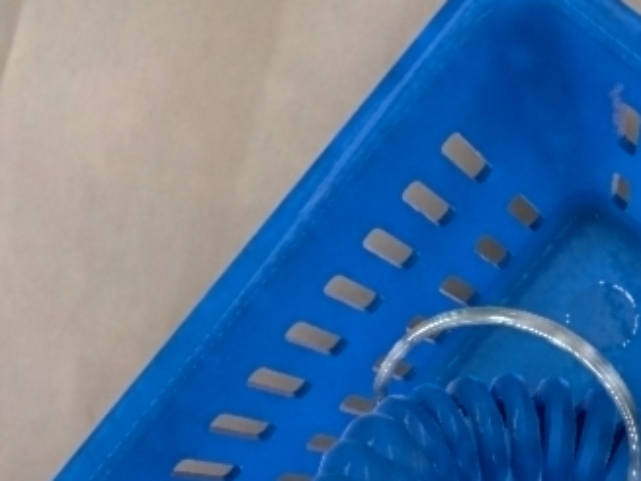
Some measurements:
lens-to-point (432, 352) distance ... 17.3 centimetres
farther from viewpoint point (530, 0) vs point (632, 192) ... Point (632, 192)
point (380, 333) camera distance ... 15.7 centimetres
point (624, 349) depth (from camera) ... 17.0 centimetres
measured depth of point (583, 253) ... 17.3 centimetres
point (147, 438) depth (from camera) ... 13.3 centimetres
